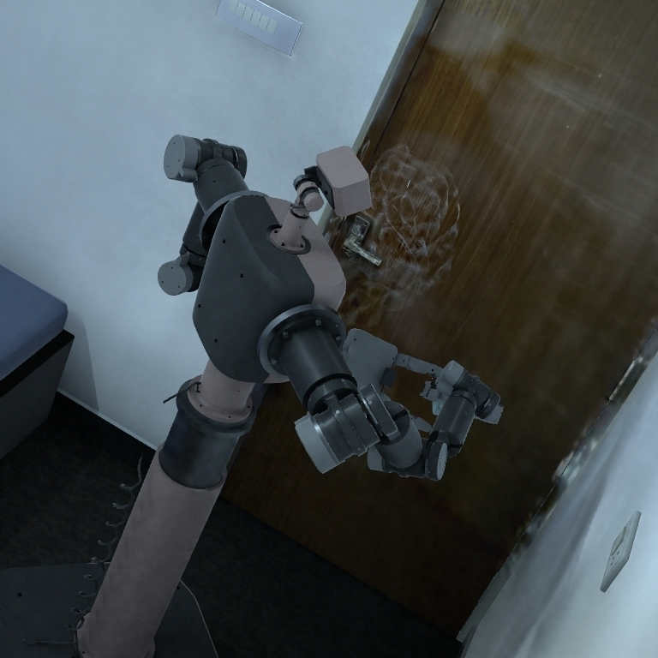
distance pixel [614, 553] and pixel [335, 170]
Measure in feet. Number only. 2.7
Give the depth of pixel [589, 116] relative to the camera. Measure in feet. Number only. 10.2
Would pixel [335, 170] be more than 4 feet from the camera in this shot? yes
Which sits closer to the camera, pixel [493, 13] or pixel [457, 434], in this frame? pixel [457, 434]
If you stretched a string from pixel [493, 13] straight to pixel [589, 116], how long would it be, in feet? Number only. 1.1
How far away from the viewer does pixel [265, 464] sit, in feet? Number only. 12.8
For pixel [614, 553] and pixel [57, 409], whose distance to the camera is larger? pixel [57, 409]
